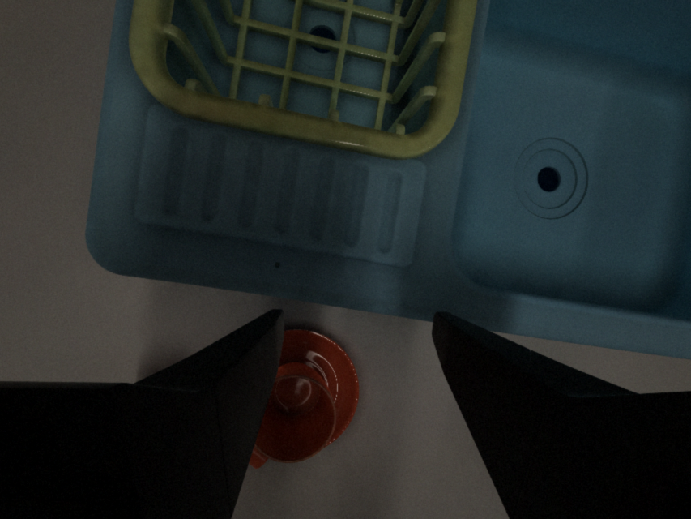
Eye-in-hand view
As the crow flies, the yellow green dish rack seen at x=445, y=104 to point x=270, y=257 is 10.4 centimetres.
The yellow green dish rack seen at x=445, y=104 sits 13.5 centimetres from the camera.
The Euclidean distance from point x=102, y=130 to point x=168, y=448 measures 13.7 centimetres.
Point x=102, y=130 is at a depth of 12.1 centimetres.
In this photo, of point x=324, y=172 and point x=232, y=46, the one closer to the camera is point x=324, y=172.
